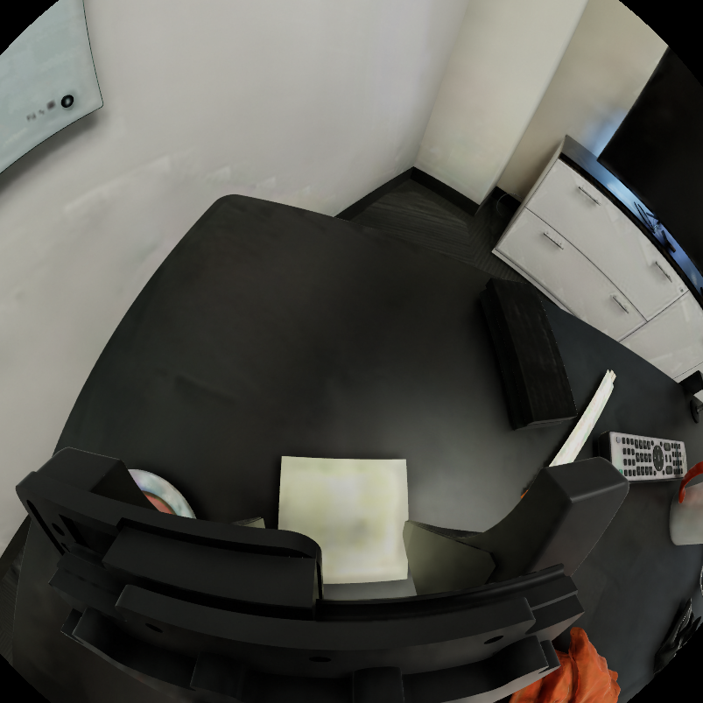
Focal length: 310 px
<question>I'd like to know how much farther the spot at pixel (470,115) is than the long white strip @ (563,458) from where the camera is. (in inches) Leave out the unit.</question>
<answer>40.9</answer>
<question>I'd like to know how much farther the spot at pixel (382,152) is than the black box @ (534,408) from where the camera is. (in inches) Leave out the unit.</question>
<answer>42.6</answer>
<question>I'd like to know how much farther the spot at pixel (291,165) is than the spot at pixel (266,336) from where the camera is. (in inches) Leave out the unit.</question>
<answer>25.5</answer>
